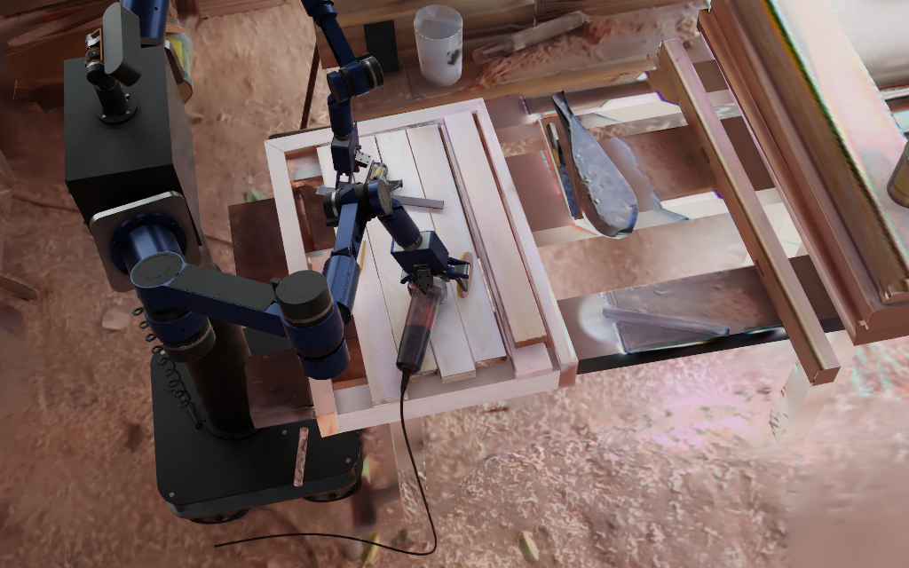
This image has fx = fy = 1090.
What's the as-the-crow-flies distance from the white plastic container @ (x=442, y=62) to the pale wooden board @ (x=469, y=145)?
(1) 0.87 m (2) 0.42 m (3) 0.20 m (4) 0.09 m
(2) 0.42 m

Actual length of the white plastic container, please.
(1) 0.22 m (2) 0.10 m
(1) 0.22 m

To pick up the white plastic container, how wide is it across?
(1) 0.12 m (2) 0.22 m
(1) 0.12 m

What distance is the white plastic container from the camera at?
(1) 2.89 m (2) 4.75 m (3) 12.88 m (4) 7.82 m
(1) 2.89 m

